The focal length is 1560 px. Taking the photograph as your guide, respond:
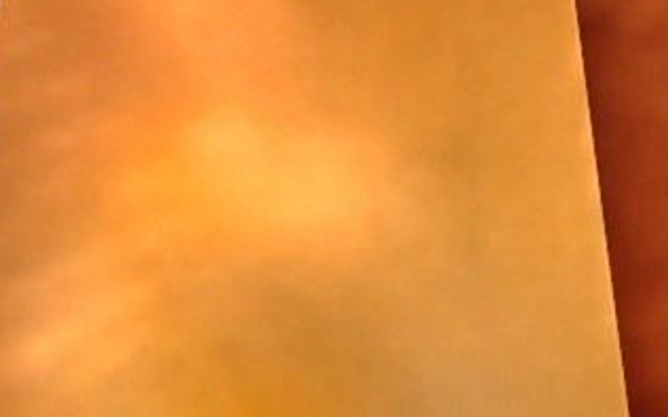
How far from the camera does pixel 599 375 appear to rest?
8.6 cm

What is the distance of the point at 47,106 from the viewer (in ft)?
0.311

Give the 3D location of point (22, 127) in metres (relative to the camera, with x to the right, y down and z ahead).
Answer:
(-0.019, -0.005, 0.094)

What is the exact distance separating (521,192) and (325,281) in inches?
0.52

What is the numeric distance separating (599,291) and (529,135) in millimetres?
11

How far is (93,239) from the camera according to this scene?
9.0cm

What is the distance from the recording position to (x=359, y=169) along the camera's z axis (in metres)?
0.093

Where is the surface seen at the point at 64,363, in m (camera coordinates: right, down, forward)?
(-0.015, 0.009, 0.086)

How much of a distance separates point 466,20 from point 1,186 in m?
0.031

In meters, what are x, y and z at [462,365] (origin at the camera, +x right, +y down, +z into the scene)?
(0.007, 0.009, 0.086)

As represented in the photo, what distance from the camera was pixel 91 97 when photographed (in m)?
0.095

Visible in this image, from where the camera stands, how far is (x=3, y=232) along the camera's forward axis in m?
0.090

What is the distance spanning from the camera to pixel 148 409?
3.38 inches

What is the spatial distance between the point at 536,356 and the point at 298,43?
0.086 ft

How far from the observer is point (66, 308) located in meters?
0.088

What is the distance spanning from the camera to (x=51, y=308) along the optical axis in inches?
3.46
